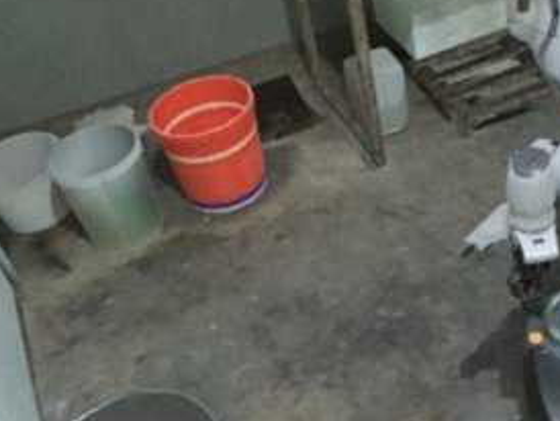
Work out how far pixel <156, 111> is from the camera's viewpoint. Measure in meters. 2.8 metres
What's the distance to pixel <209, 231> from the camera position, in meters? 2.8 metres
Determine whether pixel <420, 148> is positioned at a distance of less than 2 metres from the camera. no
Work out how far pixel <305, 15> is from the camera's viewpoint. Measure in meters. 3.2 metres
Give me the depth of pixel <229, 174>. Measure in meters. 2.8 metres
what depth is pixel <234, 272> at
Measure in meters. 2.6 metres
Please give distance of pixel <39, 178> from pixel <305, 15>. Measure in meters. 1.1 metres
